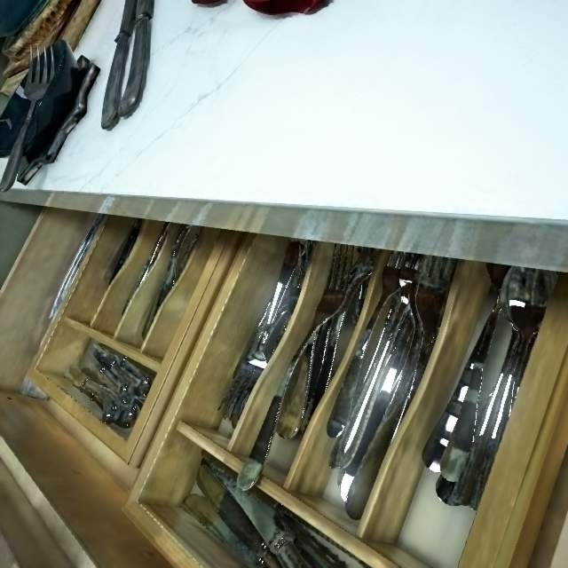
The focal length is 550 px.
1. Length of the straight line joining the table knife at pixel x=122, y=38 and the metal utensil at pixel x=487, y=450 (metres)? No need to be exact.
0.44
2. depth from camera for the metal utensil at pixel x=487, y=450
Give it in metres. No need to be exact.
0.31
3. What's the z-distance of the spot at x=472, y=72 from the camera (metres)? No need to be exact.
0.19
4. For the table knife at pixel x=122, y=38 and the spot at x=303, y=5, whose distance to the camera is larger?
table knife at pixel x=122, y=38
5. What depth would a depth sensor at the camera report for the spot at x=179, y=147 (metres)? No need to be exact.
0.33
